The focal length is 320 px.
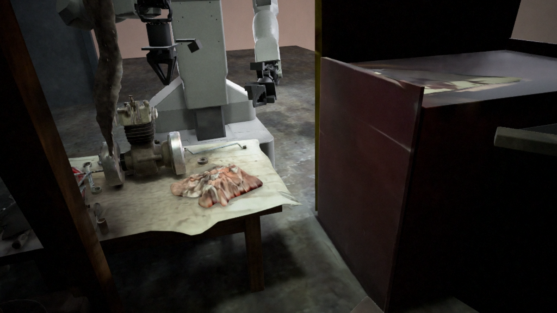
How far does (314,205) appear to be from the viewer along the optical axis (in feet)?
4.497

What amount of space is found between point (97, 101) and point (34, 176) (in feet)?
0.584

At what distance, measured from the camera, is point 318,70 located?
1057 mm

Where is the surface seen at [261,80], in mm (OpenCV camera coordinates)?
(-59, -262, 1113)

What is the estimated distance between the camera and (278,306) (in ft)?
3.041

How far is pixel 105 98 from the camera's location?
61.2cm

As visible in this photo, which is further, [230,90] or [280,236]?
[230,90]

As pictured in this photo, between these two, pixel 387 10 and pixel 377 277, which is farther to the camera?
pixel 387 10

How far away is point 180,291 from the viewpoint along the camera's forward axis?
0.984 meters

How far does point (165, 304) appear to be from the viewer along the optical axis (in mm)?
945

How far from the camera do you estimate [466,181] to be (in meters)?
0.747

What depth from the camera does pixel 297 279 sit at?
1014 mm

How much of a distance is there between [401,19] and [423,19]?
83mm

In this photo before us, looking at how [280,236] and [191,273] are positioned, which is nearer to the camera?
[191,273]

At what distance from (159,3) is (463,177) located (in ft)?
2.713

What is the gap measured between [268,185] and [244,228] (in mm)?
136

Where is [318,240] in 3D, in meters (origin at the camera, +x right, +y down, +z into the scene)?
(0.144, 0.304, 1.173)
